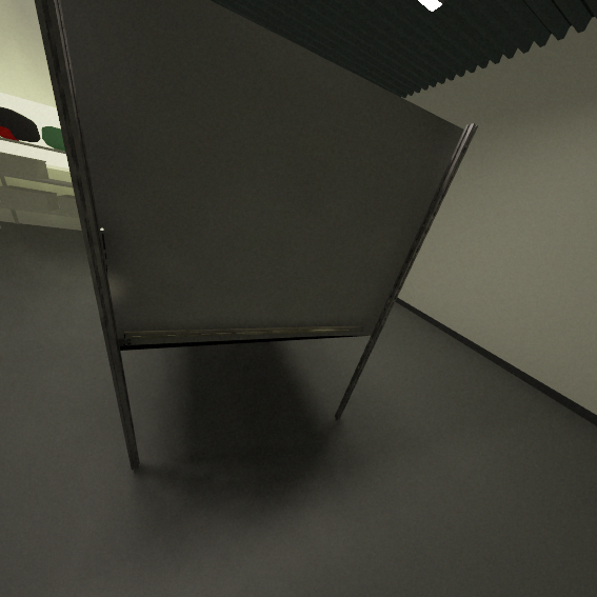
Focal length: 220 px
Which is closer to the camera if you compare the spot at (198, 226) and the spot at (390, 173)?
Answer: spot at (198, 226)
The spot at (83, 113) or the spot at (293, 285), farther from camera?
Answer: spot at (293, 285)
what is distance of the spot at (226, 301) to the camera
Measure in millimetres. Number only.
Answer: 875
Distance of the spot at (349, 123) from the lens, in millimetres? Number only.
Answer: 755
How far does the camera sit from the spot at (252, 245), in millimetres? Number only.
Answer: 814
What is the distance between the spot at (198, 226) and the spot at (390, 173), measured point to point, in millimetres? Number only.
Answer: 757
